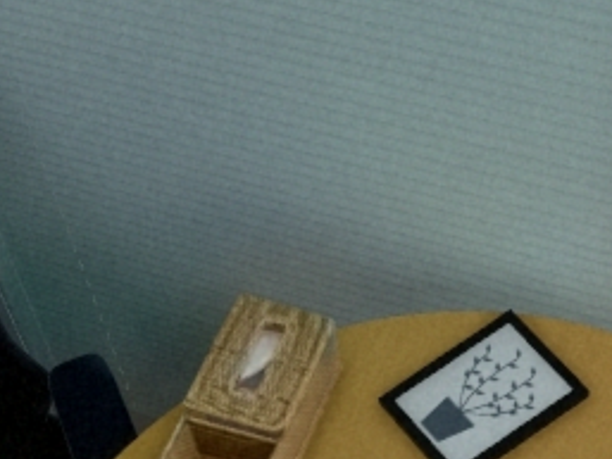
How far does the wicker tissue box at <201, 453> lie from the point of view of this shot?
(A) 1.02 m
(B) 1.91 m
B

depth of the point at <470, 319>
(A) 3.40 m
(B) 2.01 m
(C) 1.19 m
B

how far the wicker tissue box at <201, 453> from the point at <360, 455>
(A) 0.11 m
(B) 0.56 m
(C) 0.19 m
(D) 0.32 m
C

Can you tell how far the point at <348, 441> is from the camera?
(A) 0.49 m
(B) 0.97 m
(C) 1.92 m
(D) 0.25 m
C

the camera and the point at <606, 372> more than 1 m apart?
(A) No
(B) Yes
B

